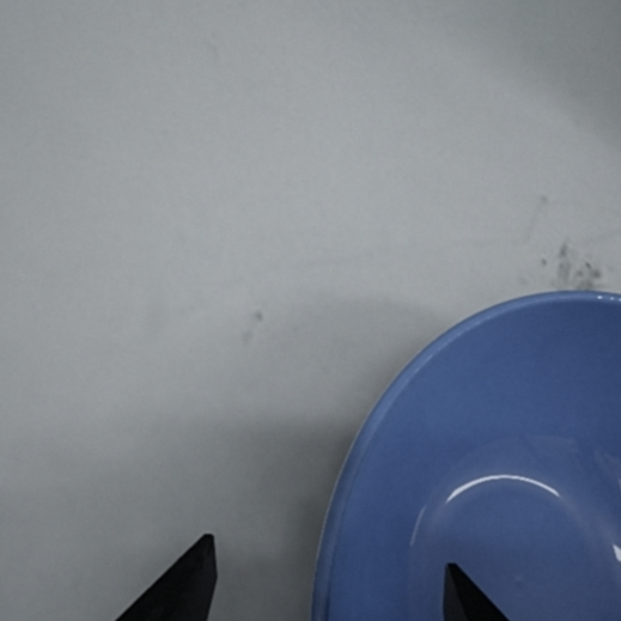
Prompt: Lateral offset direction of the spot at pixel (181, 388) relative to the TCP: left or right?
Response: For the spot at pixel (181, 388), it's left.

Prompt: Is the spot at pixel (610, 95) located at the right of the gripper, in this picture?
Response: Yep

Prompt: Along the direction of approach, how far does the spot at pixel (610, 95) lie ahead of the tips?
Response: Around 188mm forward.

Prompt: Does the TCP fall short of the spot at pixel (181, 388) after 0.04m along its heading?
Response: Yep

